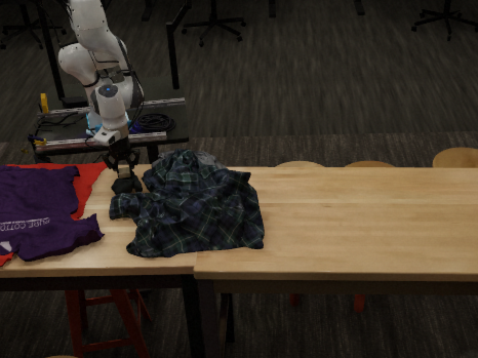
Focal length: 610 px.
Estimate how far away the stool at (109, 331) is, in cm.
257.7
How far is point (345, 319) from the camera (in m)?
3.095
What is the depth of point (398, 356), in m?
2.908
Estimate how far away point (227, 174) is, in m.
2.084
